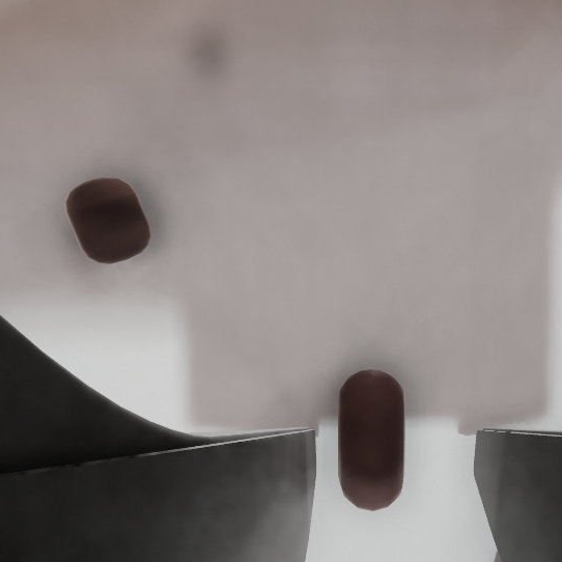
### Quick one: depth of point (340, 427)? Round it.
Roughly 9 centimeters

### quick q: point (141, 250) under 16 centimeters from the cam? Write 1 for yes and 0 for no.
1

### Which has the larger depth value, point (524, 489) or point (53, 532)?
Point (524, 489)

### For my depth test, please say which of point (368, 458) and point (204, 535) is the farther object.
Point (368, 458)

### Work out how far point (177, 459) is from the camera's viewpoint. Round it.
Roughly 3 centimeters

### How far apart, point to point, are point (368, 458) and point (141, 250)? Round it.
Roughly 6 centimeters

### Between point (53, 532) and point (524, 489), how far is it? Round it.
Roughly 7 centimeters

